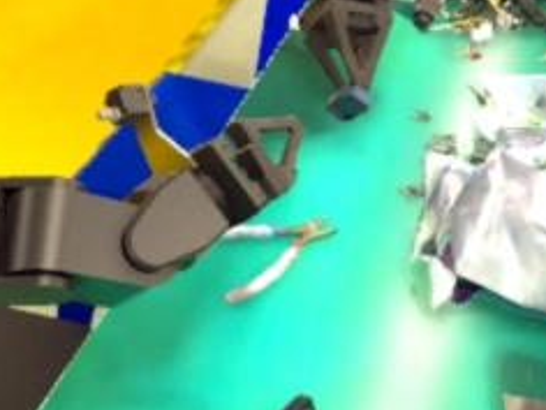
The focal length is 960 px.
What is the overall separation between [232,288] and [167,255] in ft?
0.81

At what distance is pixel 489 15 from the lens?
1.42m

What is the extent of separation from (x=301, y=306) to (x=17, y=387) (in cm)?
72.1

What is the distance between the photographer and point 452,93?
4.108ft

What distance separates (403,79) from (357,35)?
0.33 m

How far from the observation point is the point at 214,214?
726 mm

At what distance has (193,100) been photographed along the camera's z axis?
5.726 ft

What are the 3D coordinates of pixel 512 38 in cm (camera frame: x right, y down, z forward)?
(35.8, -24.9, 139.8)

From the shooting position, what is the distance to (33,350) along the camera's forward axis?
61.45 inches

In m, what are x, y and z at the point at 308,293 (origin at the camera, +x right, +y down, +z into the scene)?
(0.036, 0.083, 0.933)

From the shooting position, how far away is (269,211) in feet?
3.38

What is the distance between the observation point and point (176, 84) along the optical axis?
1.79 metres

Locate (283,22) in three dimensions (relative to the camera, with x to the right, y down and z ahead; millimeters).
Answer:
(24, -421, 2210)

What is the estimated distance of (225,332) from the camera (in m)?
0.89

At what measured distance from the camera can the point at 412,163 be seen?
3.663 ft
